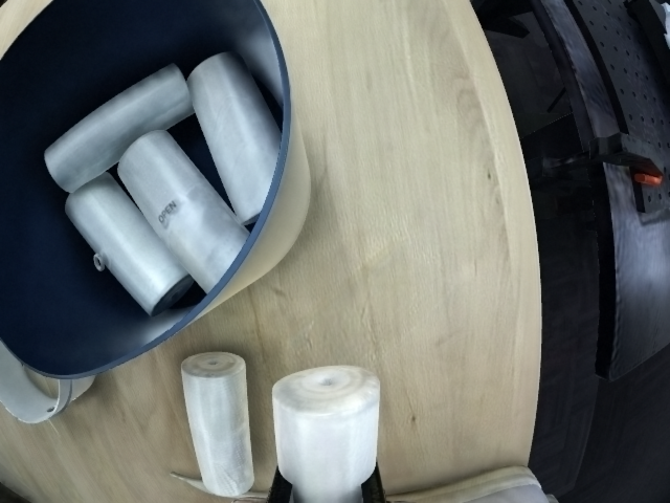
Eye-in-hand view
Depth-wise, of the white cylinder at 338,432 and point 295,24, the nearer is the white cylinder at 338,432.
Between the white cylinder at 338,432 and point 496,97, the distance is 7.3 inches.
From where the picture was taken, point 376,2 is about 5.8 inches away.
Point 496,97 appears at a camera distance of 5.9 inches.
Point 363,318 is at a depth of 6.1 inches.
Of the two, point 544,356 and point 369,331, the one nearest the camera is point 369,331.
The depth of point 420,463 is 6.2 inches.
